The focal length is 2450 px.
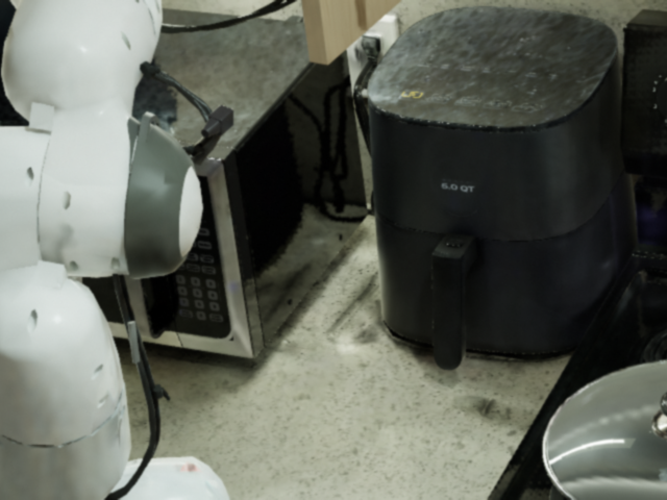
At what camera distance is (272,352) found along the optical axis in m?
2.77

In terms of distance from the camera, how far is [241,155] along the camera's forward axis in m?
2.62

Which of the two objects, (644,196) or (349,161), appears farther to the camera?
(349,161)

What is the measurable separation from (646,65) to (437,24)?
0.27m

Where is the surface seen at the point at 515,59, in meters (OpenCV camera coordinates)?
(0.198, -0.207, 2.659)

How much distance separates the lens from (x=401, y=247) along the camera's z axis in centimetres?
267.2

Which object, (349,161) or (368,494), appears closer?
(368,494)

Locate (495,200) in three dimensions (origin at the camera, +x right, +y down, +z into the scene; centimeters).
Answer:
(17.1, -5.2, 258.8)

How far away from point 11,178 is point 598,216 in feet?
3.31

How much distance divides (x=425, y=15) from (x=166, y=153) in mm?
1093

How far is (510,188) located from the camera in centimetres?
257.6

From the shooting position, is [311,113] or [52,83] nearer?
[52,83]

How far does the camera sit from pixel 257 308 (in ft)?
8.87

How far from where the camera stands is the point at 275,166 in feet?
8.85

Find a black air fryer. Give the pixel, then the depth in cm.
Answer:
(548, 124), 254.2 cm

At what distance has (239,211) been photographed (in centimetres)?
262.9

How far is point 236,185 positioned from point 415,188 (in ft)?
0.63

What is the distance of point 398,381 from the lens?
268.8cm
